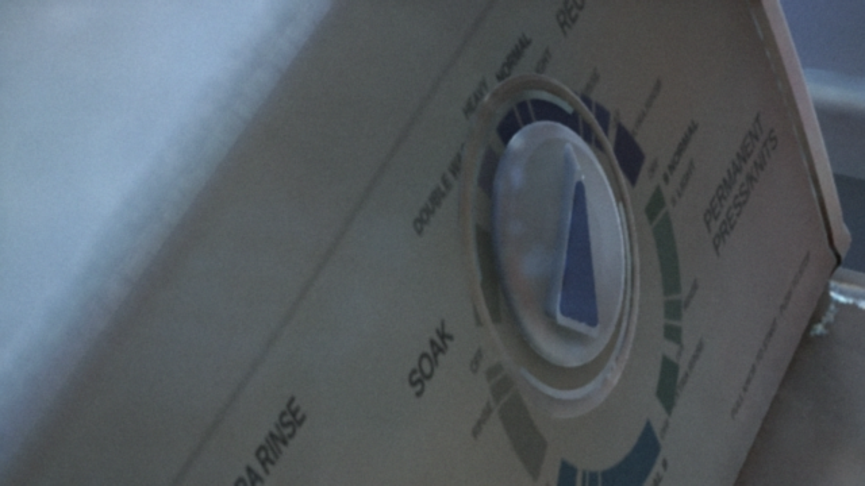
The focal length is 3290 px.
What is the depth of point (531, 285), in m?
0.673
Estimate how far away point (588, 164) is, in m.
0.699
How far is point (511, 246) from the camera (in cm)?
67.0
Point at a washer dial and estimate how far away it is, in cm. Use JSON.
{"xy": [562, 255], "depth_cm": 67.9}
